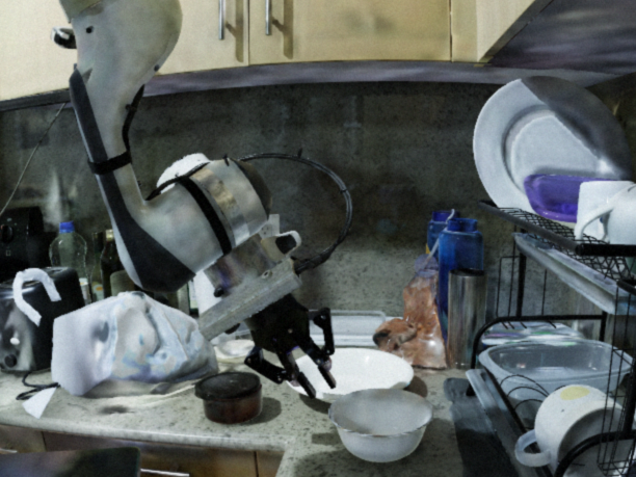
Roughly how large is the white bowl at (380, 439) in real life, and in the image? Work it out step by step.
Physical size ≈ 12.1 cm
Opposite edges: (334, 425), (426, 425)
Size in the image = 426 - 334 = 92 px
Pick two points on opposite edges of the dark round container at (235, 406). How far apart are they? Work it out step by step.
Physical size ≈ 9.3 cm
Opposite edges: (205, 415), (261, 400)
Size in the image = √((261 - 205)² + (415 - 400)²) = 58 px
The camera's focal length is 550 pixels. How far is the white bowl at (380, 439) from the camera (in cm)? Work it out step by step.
Distance from the camera = focal length × physical size / size in the image = 550 × 12.1 / 92 = 72.3 cm
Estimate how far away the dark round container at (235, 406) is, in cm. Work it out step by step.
Distance from the camera = focal length × physical size / size in the image = 550 × 9.3 / 58 = 88.2 cm
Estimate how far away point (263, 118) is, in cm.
125.9
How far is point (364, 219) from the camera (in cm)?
130.7
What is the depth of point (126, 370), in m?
0.87
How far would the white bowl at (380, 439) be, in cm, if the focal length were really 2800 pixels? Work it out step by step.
Distance from the camera = focal length × physical size / size in the image = 2800 × 12.1 / 92 = 368.3 cm
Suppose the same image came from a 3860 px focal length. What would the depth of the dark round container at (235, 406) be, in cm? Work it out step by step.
Distance from the camera = focal length × physical size / size in the image = 3860 × 9.3 / 58 = 618.9 cm
